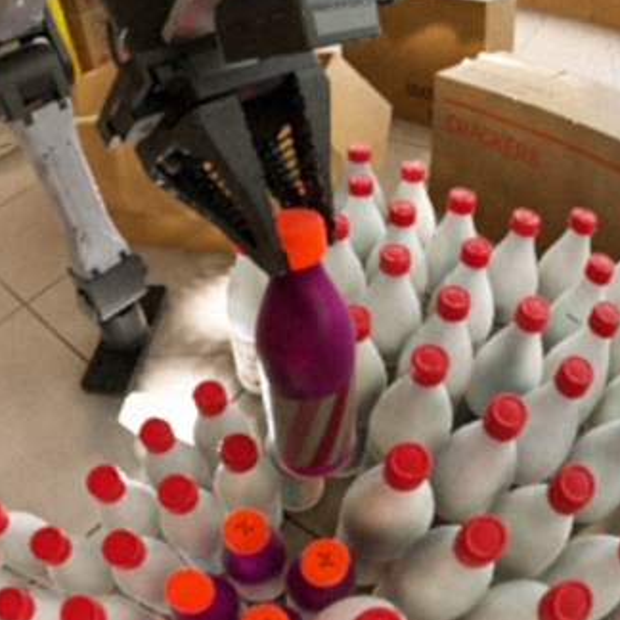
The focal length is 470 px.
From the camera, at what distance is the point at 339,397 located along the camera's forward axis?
24.5 cm

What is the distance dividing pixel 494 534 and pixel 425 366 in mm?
125

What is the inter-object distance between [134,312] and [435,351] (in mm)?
392

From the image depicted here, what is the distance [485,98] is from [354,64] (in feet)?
1.876

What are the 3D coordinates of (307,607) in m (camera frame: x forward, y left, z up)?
(0.298, -0.011, -0.217)

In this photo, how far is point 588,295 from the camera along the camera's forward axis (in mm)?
393

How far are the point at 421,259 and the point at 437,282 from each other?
1.57 inches

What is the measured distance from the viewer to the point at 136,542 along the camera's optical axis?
0.274 metres

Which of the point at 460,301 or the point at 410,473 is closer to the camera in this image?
the point at 410,473

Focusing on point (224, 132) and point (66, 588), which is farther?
point (66, 588)

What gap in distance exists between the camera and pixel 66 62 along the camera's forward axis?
354mm

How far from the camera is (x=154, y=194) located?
66.5 cm

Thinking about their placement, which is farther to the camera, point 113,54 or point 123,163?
point 123,163

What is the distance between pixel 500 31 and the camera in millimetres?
902

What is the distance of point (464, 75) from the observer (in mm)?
650

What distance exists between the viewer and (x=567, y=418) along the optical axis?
1.031 ft

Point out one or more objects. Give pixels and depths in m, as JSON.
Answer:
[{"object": "small purple bottle", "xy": [320, 368], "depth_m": 0.225}]

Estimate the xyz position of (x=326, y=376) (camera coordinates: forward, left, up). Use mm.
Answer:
(230, -9, -32)
